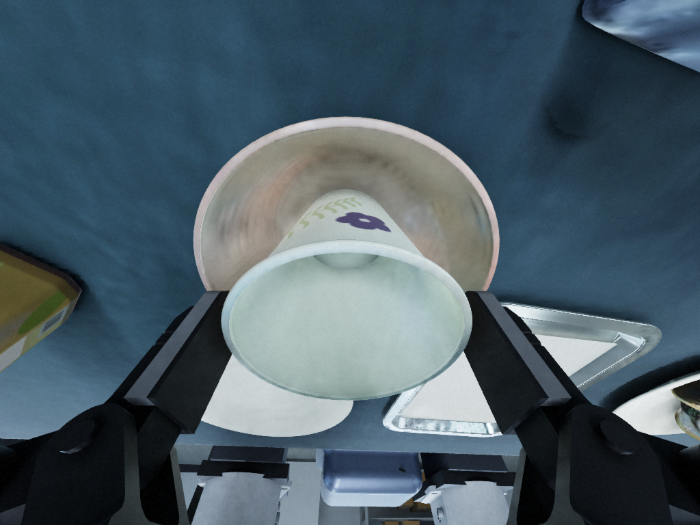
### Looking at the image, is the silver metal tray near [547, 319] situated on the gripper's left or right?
Right

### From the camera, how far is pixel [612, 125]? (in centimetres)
11.0 centimeters

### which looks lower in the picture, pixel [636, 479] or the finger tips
Pixel [636, 479]

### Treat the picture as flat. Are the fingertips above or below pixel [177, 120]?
Below

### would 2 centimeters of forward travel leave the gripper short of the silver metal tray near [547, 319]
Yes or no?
Yes

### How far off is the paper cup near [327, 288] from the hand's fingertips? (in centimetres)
4.4 centimeters

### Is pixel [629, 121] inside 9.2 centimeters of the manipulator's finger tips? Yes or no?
No

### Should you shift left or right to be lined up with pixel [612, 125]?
Right

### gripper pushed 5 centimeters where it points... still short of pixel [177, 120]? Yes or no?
Yes

